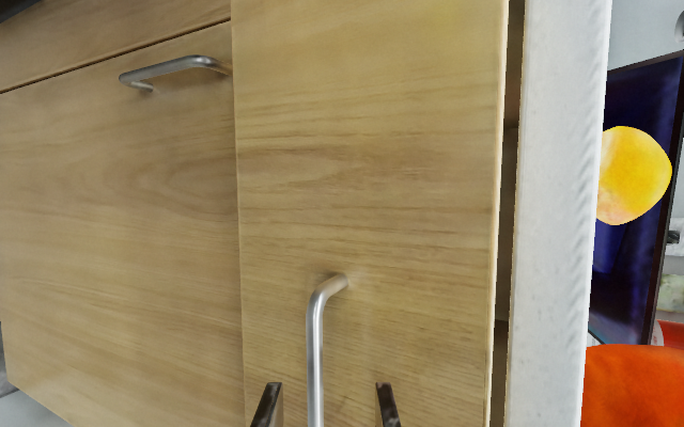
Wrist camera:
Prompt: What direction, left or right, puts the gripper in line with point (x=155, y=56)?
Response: left

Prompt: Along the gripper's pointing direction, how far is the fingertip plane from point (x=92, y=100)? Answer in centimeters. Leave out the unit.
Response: 21.9

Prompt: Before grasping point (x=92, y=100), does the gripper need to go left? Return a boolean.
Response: True

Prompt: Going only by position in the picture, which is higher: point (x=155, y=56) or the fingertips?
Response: Point (x=155, y=56)

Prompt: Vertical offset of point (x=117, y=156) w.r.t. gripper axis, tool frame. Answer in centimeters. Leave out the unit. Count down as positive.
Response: -12.4

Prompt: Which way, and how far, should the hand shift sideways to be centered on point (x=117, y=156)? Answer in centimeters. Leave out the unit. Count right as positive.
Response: -22.5

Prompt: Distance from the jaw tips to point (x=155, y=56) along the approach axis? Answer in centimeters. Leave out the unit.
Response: 16.7

